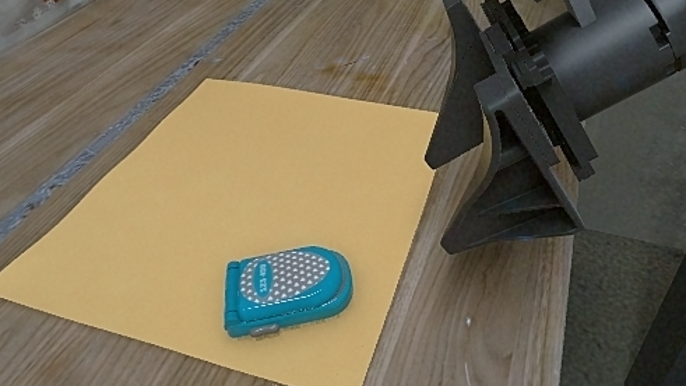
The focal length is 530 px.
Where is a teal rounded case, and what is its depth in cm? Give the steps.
Position in the image: (305, 287)
Endpoints: (225, 303), (351, 278)
Size in the image = √((351 − 225)² + (303 − 278)²) = 128 px
Actual size ≈ 8.9 cm
Distance = focal length × actual size / size in the image = 530 × 8.9 / 128 = 36.9 cm
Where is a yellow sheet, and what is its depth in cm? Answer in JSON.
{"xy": [313, 176], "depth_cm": 49.2}
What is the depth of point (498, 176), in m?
0.272
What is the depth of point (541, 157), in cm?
24.2
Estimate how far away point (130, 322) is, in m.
0.380
